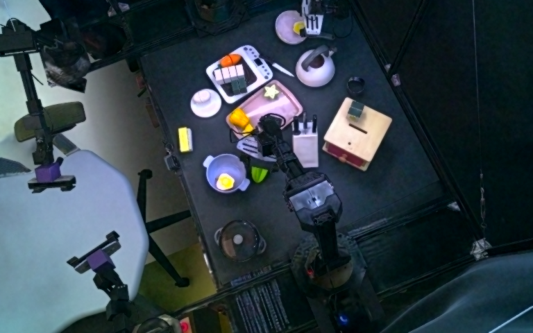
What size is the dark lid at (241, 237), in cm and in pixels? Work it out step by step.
True size ≈ 12.0 cm
Endpoints: (224, 255), (254, 225)
Size in the image = √((254 - 224)² + (255 - 225)²) = 42 px
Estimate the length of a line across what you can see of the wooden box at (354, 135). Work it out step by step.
True size ≈ 17.7 cm
Endpoints: (341, 161), (369, 107)
Size in the image = √((369 - 341)² + (161 - 107)²) = 61 px
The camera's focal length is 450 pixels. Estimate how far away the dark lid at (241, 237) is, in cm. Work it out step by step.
Depth = focal length × true size / size in the image = 450 × 12.0 / 42 = 128.6 cm
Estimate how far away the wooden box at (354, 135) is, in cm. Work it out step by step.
Depth = focal length × true size / size in the image = 450 × 17.7 / 61 = 130.6 cm
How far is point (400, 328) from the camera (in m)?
1.039
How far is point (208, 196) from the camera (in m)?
1.389
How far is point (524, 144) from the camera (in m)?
0.935
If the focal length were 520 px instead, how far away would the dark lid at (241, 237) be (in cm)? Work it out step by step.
Depth = focal length × true size / size in the image = 520 × 12.0 / 42 = 148.6 cm
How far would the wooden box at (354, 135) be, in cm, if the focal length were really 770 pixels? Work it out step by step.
Depth = focal length × true size / size in the image = 770 × 17.7 / 61 = 223.4 cm
